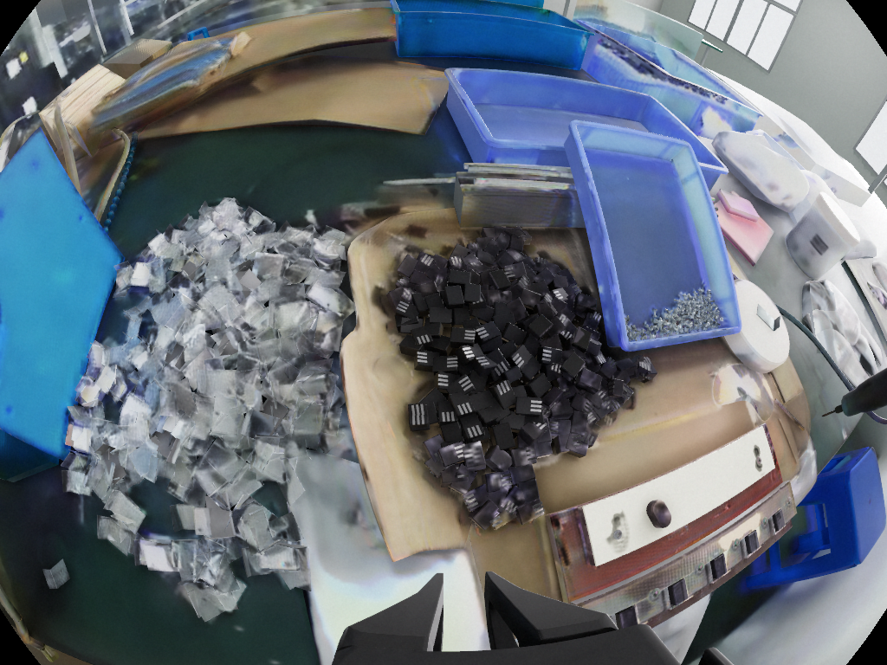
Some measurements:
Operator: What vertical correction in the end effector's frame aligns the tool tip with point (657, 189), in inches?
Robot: The TCP, moving up or down in the tool frame to center on point (657, 189), needs to go 10.7 inches up.
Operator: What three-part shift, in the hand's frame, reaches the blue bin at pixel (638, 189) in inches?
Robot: That's 7.5 inches to the right, 10.5 inches up and 6.5 inches forward.
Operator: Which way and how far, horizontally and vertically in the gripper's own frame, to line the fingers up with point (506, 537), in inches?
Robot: In the end effector's frame, pointing the fingers straight at point (506, 537) calls for a shift of 1.3 inches to the right and 0.9 inches down.
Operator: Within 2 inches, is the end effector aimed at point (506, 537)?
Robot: Yep.
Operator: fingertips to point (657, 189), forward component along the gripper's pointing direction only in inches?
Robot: Point (657, 189): 6.6 inches.
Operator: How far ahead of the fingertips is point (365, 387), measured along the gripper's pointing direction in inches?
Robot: 4.4 inches from the fingertips.
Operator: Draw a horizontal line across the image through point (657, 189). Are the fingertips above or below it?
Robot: The fingertips appear below point (657, 189) in the image.
